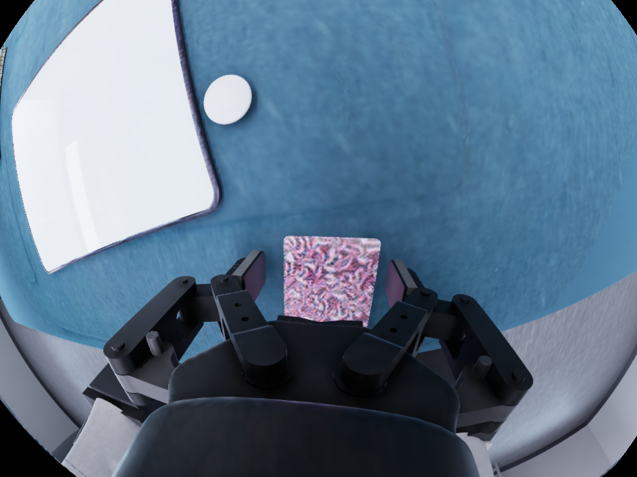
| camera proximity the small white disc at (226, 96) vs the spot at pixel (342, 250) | small white disc at (226, 96) |
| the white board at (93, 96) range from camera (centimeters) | 12.6 |
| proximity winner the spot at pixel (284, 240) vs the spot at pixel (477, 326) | spot at pixel (477, 326) |
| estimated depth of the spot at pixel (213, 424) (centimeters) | 2.5 |
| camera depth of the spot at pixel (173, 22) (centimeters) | 10.9 |
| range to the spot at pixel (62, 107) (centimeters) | 12.8 |
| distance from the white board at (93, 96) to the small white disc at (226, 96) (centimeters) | 13.4 |
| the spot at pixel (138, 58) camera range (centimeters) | 11.7 |
